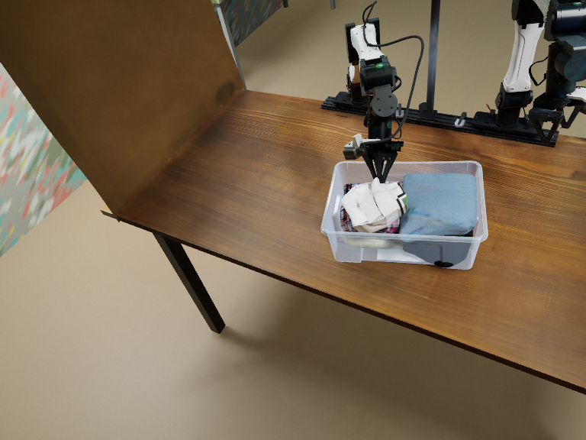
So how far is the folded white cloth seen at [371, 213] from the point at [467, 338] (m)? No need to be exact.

It's about 0.36 m.

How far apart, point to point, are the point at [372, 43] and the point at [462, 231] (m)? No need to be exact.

approx 0.52 m

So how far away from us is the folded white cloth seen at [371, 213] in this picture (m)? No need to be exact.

It's 1.10 m away.

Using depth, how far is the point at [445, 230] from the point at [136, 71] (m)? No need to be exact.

Best guess: 1.09 m.

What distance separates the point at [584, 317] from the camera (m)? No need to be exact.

Around 0.99 m.

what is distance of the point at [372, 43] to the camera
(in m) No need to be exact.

Roughly 1.13 m.

